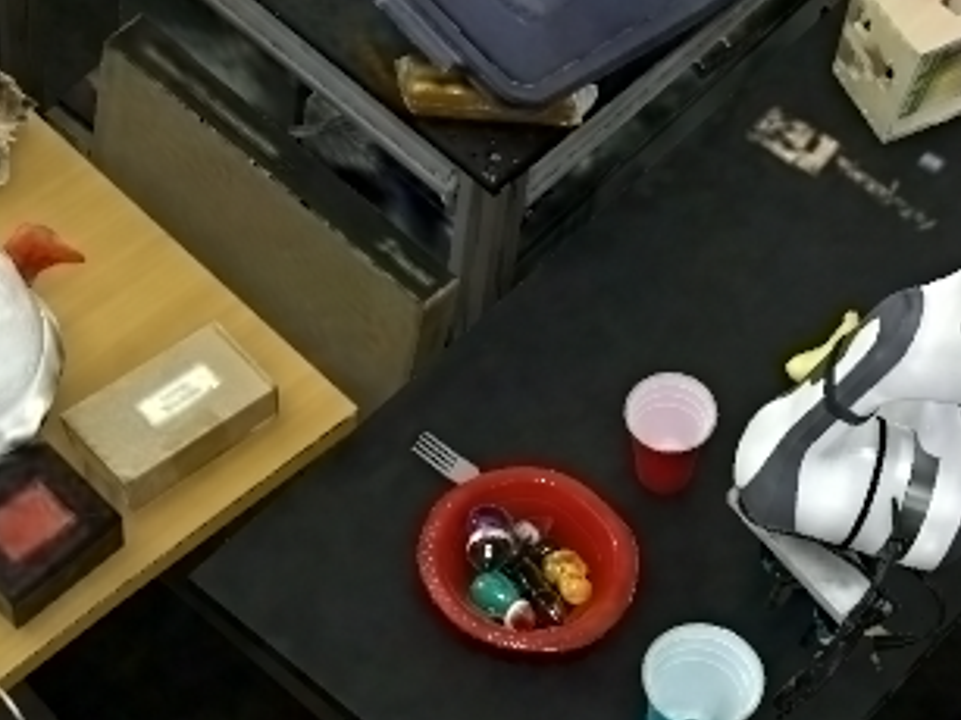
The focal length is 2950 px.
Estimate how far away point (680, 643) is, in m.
2.368
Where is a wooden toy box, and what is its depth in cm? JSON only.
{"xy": [943, 70], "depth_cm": 274.4}
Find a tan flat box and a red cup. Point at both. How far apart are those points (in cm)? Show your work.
Tan flat box: pixel (170, 405), depth: about 244.2 cm
Red cup: pixel (668, 424), depth: about 254.9 cm
Offset across the image: about 41.0 cm
Depth offset = 254.9 - 244.2 = 10.7 cm
Total distance = sqrt(offset across the image^2 + depth offset^2) = sqrt(41.0^2 + 10.7^2) = 42.4 cm
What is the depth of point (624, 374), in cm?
261.3
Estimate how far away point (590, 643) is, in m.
2.417
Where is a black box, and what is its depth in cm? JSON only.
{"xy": [23, 552], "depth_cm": 234.6}
